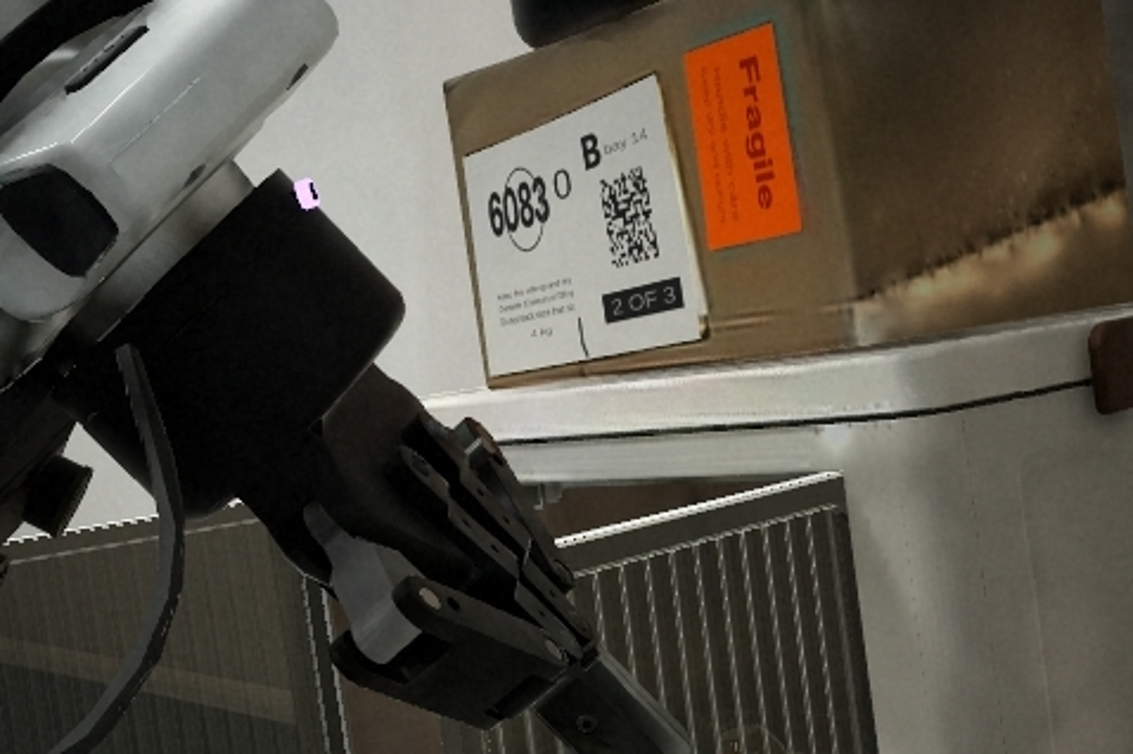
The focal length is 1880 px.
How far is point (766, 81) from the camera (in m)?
0.73
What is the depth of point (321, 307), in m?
0.41
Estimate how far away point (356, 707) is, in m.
1.00
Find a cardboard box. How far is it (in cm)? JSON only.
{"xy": [570, 152], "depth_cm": 83.9}
